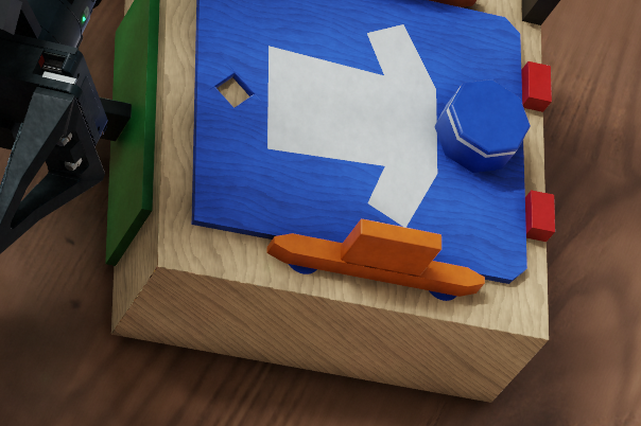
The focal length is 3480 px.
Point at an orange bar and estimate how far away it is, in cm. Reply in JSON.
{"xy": [380, 261], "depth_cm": 183.6}
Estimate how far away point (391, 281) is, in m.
1.854
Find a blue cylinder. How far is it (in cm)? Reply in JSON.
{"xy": [488, 134], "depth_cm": 188.7}
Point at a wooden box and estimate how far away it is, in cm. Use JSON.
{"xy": [304, 324], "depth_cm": 186.1}
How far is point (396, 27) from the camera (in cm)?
192.8
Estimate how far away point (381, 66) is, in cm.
191.1
